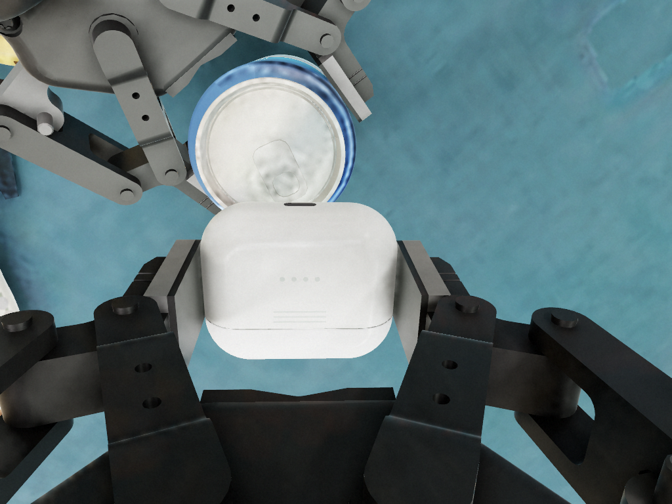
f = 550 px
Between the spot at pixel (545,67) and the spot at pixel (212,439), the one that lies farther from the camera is the spot at pixel (545,67).
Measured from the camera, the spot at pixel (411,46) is 0.29 meters away.
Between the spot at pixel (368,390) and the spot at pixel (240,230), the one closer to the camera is the spot at pixel (368,390).
